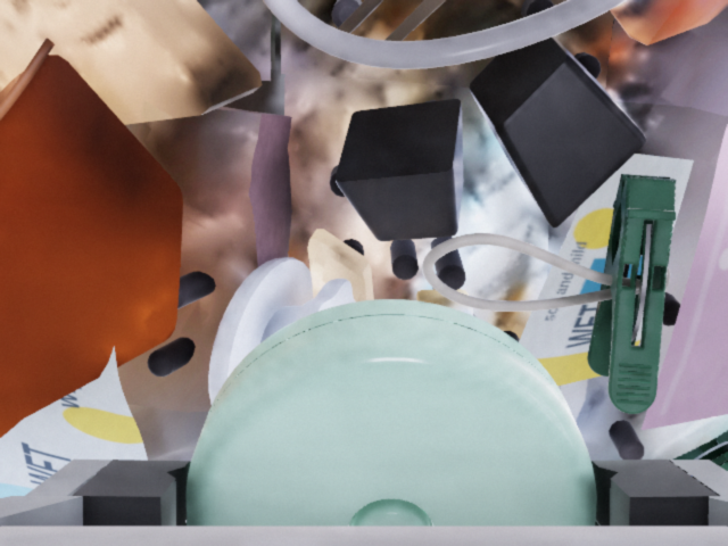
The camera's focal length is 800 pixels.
Question: Is the light grey ring at x=542, y=27 inside 0.2 m of the manipulator's finger tips? True or false?
Answer: true

Question: Does the TCP fall short of the green peg at x=620, y=307 after 0.03 m along its heading? True or false?
Answer: true

Question: how far ahead of the gripper tips is the black block at x=380, y=157 along its axis
No need to be exact. Tell me briefly.
Answer: 0.07 m along the approach axis.

Question: Horizontal alignment with the green peg at x=620, y=307 requires moving which way, left or right? Tell me briefly.
Answer: It's right for the green peg at x=620, y=307.

